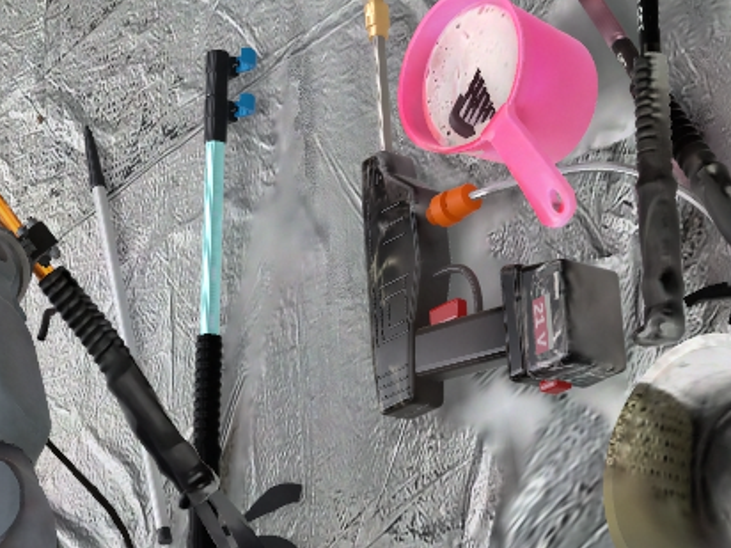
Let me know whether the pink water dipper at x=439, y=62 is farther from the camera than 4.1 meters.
No.
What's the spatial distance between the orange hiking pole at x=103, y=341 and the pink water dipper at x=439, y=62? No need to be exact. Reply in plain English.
About 0.4 meters apart.
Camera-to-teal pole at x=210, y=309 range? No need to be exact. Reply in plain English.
It's roughly 2.9 meters from the lens.
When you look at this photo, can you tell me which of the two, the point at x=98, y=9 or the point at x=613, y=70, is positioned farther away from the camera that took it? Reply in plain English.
The point at x=98, y=9 lies farther out.
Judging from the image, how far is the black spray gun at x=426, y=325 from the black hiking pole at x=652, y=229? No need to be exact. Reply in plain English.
Roughly 0.3 meters.
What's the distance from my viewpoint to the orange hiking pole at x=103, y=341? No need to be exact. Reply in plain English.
2.8 meters.
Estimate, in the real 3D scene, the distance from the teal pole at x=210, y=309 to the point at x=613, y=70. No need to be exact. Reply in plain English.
Close to 0.5 meters.
